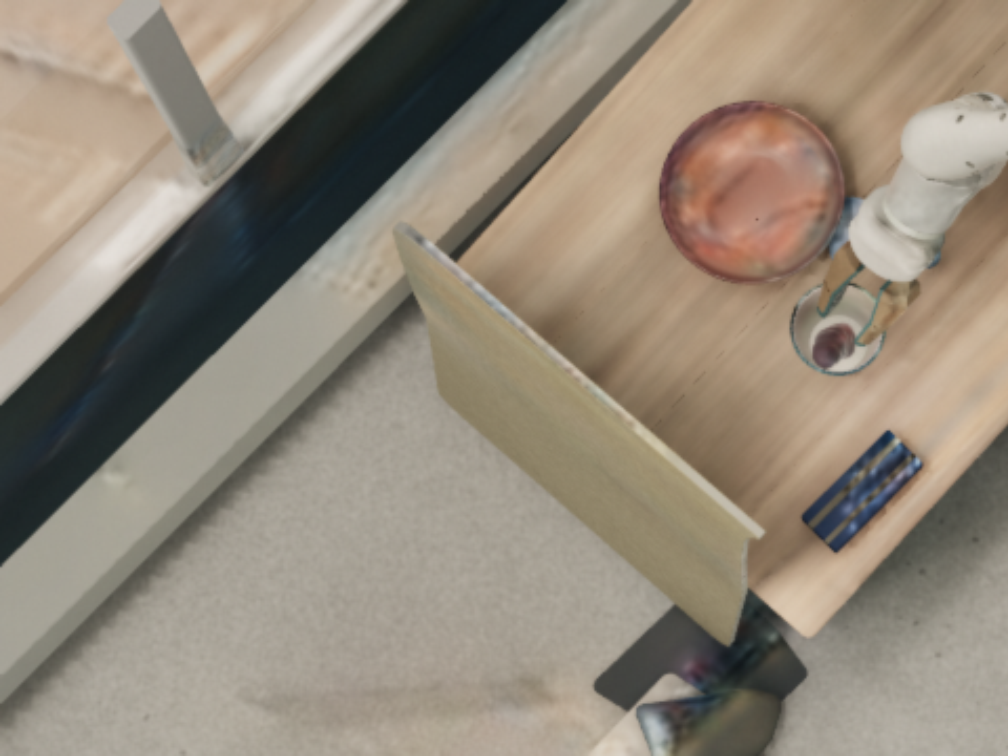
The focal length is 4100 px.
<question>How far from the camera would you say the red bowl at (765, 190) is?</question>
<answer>~4.61 meters</answer>
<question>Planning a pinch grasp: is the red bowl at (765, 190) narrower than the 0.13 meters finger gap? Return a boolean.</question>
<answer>false</answer>
